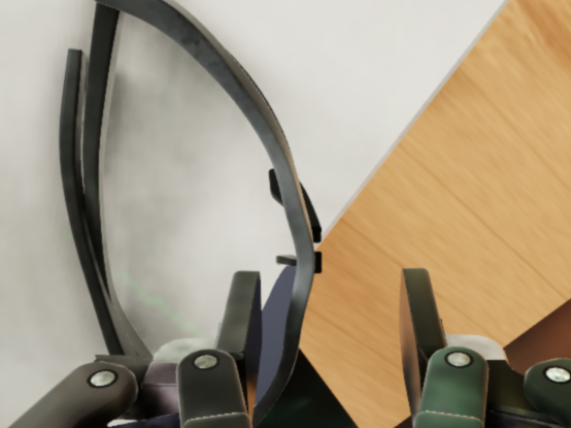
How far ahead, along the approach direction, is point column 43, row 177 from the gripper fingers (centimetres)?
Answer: 1.6 cm
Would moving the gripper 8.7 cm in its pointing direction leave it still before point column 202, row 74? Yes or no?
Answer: no
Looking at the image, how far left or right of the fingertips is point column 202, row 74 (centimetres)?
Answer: left: 3.5 cm
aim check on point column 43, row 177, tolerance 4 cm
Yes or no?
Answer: no
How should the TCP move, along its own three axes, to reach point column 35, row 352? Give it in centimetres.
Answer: left: 8.3 cm, down: 2.4 cm and forward: 1.1 cm
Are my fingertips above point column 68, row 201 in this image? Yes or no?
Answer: no
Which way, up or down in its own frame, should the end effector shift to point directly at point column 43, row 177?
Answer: up
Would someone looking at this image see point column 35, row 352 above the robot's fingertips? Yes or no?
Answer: no
